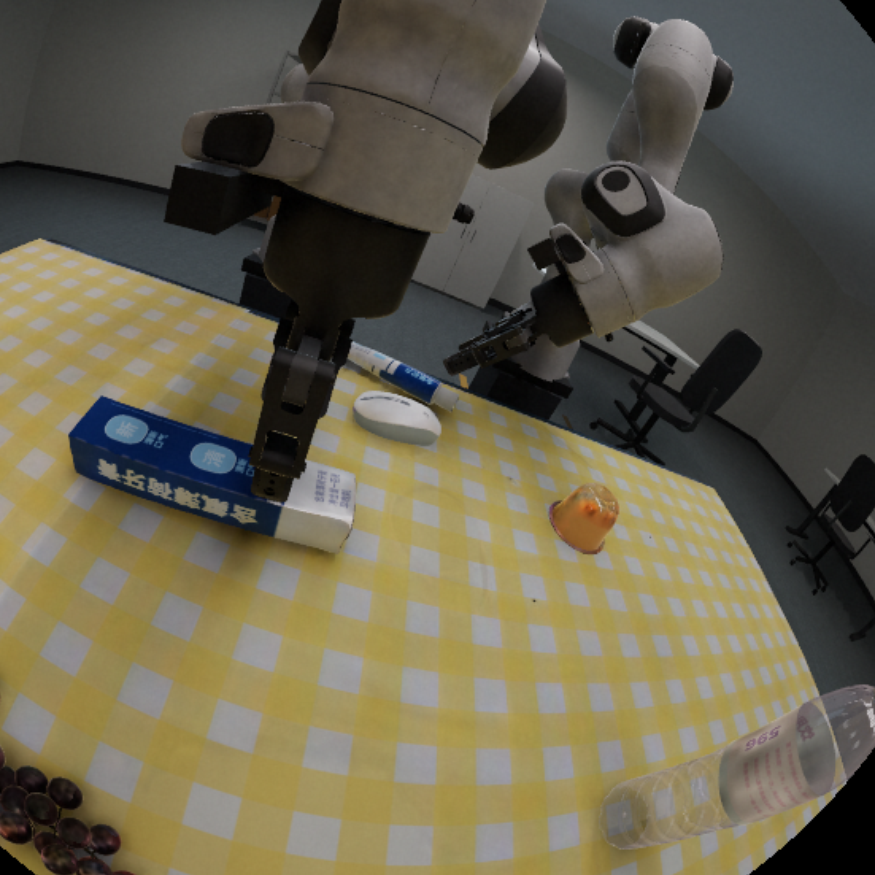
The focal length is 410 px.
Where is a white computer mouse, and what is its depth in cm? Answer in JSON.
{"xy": [397, 410], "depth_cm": 43.9}
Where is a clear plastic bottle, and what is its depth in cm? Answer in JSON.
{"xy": [628, 791], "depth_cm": 15.2}
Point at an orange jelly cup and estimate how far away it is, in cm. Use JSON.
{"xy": [597, 512], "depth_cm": 38.6}
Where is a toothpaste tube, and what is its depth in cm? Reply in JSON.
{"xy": [381, 362], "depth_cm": 52.5}
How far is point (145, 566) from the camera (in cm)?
22.4
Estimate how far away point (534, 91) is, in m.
0.194
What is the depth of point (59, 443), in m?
0.262
